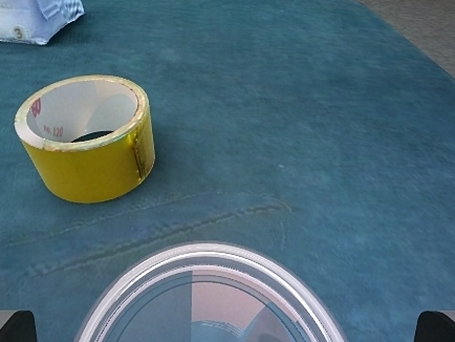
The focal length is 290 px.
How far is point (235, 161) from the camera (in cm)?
24.2
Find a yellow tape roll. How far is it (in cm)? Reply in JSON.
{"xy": [95, 108], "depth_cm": 25.0}
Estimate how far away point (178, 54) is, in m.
0.38
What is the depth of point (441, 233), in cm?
19.4
